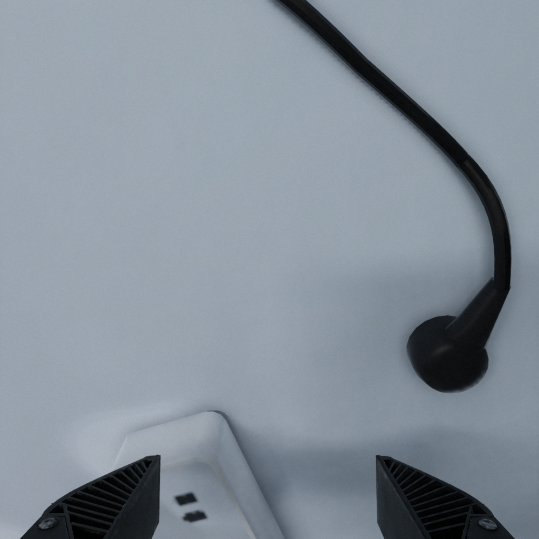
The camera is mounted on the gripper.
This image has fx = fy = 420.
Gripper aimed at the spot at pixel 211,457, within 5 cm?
Yes.

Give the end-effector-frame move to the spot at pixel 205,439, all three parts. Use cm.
left: 3.7, up: 0.1, forward: 2.8

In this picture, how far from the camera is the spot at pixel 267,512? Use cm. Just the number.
24.5

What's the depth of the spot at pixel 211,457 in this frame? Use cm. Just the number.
19.9

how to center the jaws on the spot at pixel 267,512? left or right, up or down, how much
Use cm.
left: 0.7, down: 5.6

